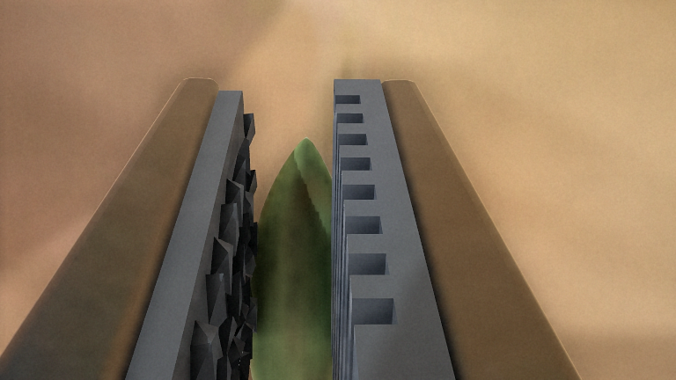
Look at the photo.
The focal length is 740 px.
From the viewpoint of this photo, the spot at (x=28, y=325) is 1.3 in away.
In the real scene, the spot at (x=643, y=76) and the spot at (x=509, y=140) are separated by 0.8 in, point to point.
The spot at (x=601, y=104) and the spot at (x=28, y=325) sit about 3.2 in from each other.
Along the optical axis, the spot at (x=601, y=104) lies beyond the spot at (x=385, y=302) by 2.4 in.
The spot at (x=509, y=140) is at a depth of 3.8 in.
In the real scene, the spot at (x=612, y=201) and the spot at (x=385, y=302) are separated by 2.8 in, point to point.
